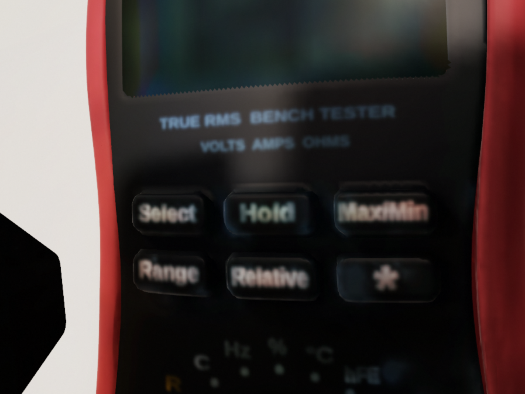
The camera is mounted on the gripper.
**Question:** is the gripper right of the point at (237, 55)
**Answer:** yes

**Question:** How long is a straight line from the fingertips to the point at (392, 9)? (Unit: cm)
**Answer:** The point at (392, 9) is 4.3 cm away.

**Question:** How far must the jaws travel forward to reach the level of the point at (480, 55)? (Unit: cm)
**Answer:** The point at (480, 55) is 1.0 cm ahead.

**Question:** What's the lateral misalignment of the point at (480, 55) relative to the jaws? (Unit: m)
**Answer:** About 0.023 m right.

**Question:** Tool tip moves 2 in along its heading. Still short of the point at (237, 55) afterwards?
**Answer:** no

